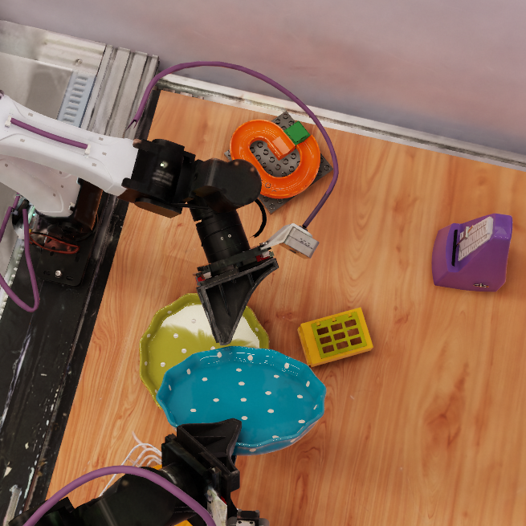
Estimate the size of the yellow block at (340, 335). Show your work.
Real span ≈ 10.4 cm
Endpoints: (302, 346), (367, 328)
Apparent span = √((367 - 302)² + (346 - 328)²) = 67 px
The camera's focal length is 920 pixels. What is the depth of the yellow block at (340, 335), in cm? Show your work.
Distance = focal length × real span / apparent span = 920 × 10.4 / 67 = 142.8 cm
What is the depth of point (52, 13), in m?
1.489
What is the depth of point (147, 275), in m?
1.438
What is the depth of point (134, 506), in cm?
81.4
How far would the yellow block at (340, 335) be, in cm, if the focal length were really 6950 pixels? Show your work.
Distance = focal length × real span / apparent span = 6950 × 10.4 / 67 = 1078.8 cm
